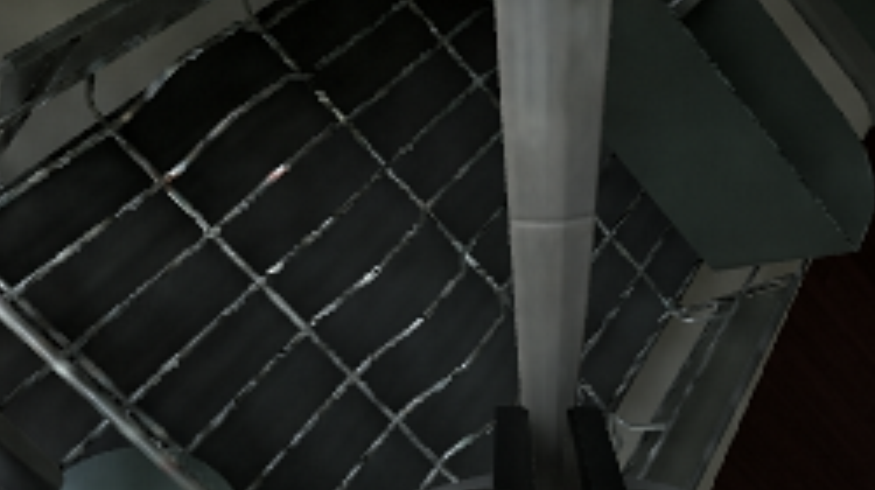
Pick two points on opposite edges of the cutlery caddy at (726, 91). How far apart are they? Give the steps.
Actual size ≈ 11.7 cm
Endpoints: (626, 166), (790, 44)
Size in the image = sqrt((790 - 626)^2 + (166 - 44)^2) = 204 px
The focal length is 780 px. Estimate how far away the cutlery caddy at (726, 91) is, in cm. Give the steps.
Depth = focal length * actual size / size in the image = 780 * 11.7 / 204 = 44.7 cm
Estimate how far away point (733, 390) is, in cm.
40.8
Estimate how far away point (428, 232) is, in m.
0.436
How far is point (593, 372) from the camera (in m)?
0.471
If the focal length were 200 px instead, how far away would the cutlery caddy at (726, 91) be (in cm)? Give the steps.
Depth = focal length * actual size / size in the image = 200 * 11.7 / 204 = 11.5 cm
